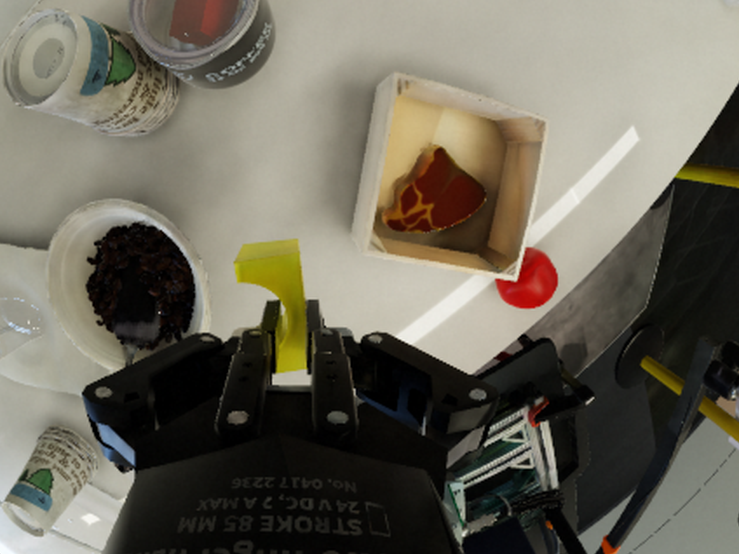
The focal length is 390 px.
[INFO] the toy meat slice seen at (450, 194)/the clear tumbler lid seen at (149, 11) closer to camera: the clear tumbler lid
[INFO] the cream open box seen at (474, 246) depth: 35.4 centimetres
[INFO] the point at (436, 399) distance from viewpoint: 11.2 centimetres
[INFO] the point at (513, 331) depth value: 39.7 centimetres
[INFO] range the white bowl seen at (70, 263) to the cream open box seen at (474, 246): 36.6 centimetres
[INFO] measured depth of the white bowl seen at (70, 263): 26.4 centimetres
